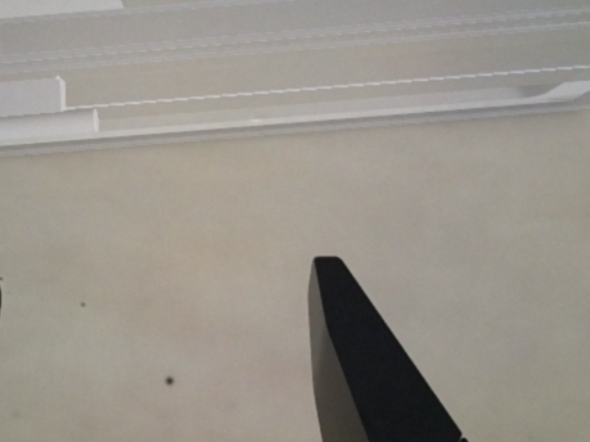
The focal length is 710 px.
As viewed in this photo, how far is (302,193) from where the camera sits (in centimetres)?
26.2

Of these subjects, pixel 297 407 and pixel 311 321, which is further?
pixel 297 407

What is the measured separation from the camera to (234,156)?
0.261 m

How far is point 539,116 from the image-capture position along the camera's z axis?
27.5cm

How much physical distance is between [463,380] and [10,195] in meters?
0.176

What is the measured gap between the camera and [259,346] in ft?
0.838

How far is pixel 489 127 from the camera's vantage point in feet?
0.893

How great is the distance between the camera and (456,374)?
26.2 cm

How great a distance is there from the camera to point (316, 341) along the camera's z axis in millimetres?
105

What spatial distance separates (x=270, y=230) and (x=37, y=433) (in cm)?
10.9

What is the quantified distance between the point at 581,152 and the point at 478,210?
0.146 ft

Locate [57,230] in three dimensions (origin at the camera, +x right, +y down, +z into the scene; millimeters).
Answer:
(-87, 4, 252)

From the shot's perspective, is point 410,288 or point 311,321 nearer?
point 311,321

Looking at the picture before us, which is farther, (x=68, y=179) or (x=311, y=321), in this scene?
(x=68, y=179)

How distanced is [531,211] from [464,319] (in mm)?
47

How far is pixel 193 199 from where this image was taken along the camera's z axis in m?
0.258

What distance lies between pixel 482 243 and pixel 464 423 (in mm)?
64

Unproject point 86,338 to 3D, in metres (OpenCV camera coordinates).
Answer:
(-0.074, 0.042, 0.249)

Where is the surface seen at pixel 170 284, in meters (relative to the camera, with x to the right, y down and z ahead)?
(-0.045, 0.023, 0.254)

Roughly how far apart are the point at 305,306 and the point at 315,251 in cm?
2.0

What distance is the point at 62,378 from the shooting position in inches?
9.72
